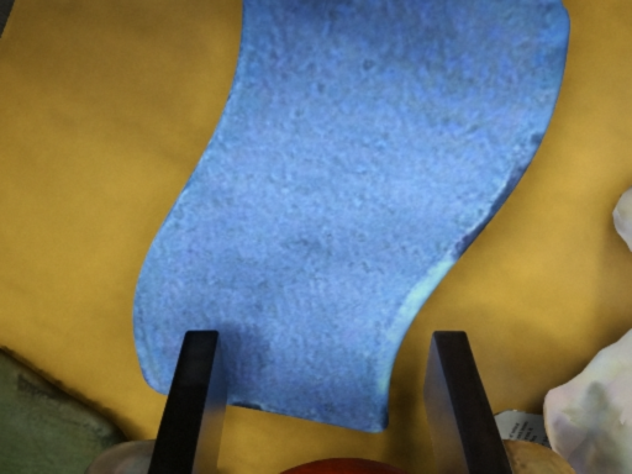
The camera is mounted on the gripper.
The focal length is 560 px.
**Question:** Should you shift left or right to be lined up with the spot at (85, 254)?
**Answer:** left

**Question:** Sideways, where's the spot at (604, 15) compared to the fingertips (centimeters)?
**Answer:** 6.0 cm right to line up with the spot at (604, 15).

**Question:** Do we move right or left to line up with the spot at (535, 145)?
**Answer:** It's right for the spot at (535, 145).

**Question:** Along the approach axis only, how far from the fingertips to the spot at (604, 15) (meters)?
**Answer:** Estimated 0.038 m.

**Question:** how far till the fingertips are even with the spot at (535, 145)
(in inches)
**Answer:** It's 0.5 in.

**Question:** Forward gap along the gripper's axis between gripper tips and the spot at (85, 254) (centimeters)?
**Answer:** 2.6 cm along the approach axis.

